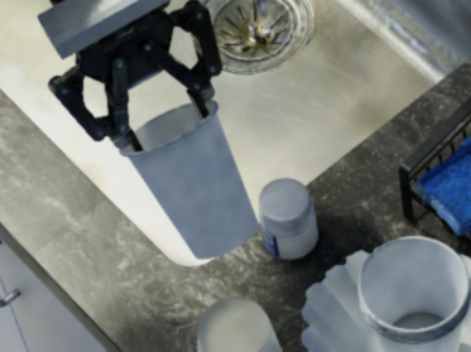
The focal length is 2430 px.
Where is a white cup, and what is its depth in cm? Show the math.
Pixel: (438, 293)
Edges: (357, 285), (469, 285)
Size in the image = 469 - 357 = 112 px
Physical size ≈ 8.9 cm
Distance = focal length * physical size / size in the image = 2430 * 8.9 / 112 = 193.1 cm
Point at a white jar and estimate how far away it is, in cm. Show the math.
Pixel: (296, 247)
Edges: (262, 238), (316, 229)
Size in the image = sqrt((316 - 262)^2 + (238 - 229)^2) = 55 px
Physical size ≈ 4.7 cm
Distance = focal length * physical size / size in the image = 2430 * 4.7 / 55 = 207.7 cm
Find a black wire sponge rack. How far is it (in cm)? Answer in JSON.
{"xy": [413, 160], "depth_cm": 204.7}
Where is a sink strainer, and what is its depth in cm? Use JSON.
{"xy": [248, 39], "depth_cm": 247.2}
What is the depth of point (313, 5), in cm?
245.2
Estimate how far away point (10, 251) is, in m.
2.268
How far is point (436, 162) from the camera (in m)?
2.151
